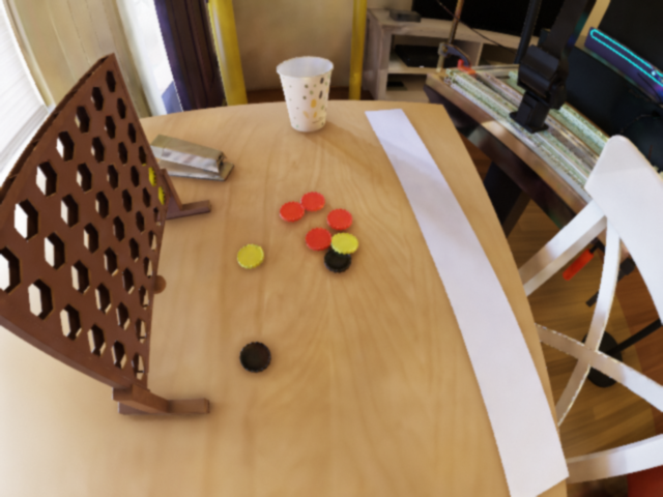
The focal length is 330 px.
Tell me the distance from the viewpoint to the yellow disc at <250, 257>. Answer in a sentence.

Along the camera's viewing axis, the yellow disc at <250, 257> is 38.1 cm out.

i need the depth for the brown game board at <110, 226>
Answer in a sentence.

The depth of the brown game board at <110, 226> is 23.1 cm.

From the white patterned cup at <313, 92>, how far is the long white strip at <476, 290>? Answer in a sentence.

The real-world distance between the white patterned cup at <313, 92> and the long white strip at <476, 290> is approximately 36.6 cm.

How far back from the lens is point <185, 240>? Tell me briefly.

Point <185, 240> lies at roughly 40.1 cm from the camera.

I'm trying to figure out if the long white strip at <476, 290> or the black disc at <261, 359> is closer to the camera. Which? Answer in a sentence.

Checking the long white strip at <476, 290> against the black disc at <261, 359>, the one with less depth is the black disc.

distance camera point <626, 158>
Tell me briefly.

From the lens, point <626, 158> is about 28.3 cm away.

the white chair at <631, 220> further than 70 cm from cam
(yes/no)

no

